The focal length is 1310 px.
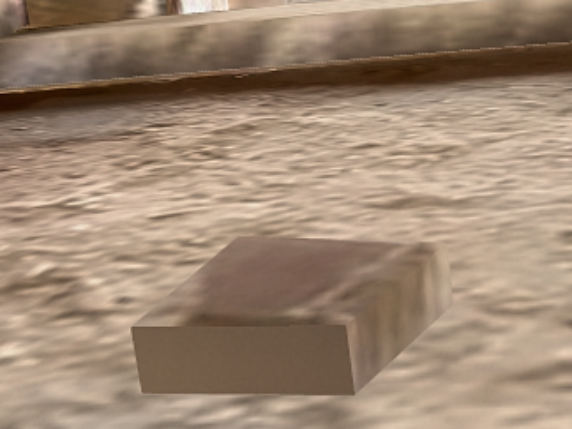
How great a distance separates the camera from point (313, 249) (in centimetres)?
26.6

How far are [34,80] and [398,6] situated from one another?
17.4 cm

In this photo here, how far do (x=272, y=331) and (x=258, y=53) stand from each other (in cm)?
36.6

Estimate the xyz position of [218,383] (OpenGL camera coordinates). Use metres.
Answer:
(-0.012, -0.030, -0.234)

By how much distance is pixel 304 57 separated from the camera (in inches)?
22.70

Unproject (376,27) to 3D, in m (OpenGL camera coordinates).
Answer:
(0.039, 0.081, -0.565)

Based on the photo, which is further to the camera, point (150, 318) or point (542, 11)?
point (542, 11)

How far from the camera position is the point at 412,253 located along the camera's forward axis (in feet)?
0.836

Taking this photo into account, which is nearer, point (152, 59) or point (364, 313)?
point (364, 313)

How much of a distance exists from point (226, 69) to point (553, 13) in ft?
0.481

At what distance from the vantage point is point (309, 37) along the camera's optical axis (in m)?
0.573

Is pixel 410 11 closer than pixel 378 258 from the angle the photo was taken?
No

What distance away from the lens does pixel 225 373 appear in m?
0.233

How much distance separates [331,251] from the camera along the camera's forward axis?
0.263m

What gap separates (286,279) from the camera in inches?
9.81

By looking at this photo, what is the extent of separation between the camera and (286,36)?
576mm

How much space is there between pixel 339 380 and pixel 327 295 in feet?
0.059
